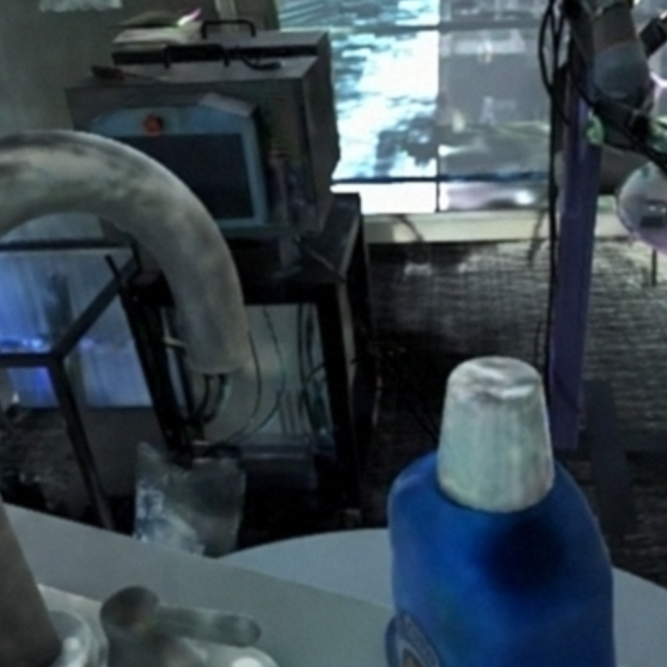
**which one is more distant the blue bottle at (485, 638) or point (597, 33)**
point (597, 33)

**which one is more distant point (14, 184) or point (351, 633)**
point (351, 633)

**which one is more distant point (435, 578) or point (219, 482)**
point (219, 482)

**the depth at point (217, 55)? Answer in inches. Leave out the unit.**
69.7

